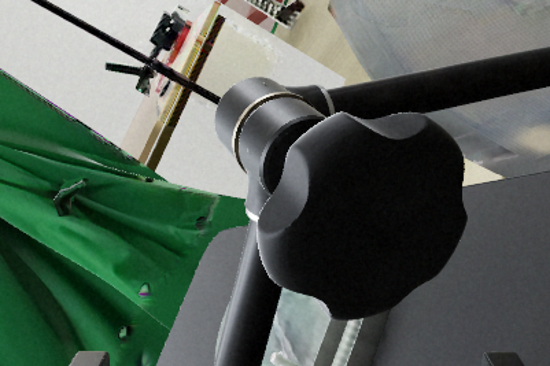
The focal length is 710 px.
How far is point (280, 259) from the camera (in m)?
0.21
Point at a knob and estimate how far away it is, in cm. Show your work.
Pixel: (346, 213)
Opposite edges: (310, 295), (426, 115)
Span in the image = sqrt((426 - 310)**2 + (295 - 115)**2) = 214 px
True span ~ 6.6 cm
Depth = focal length * true span / span in the image = 710 * 6.6 / 214 = 21.9 cm
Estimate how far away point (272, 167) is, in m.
0.27
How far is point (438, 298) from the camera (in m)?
0.52
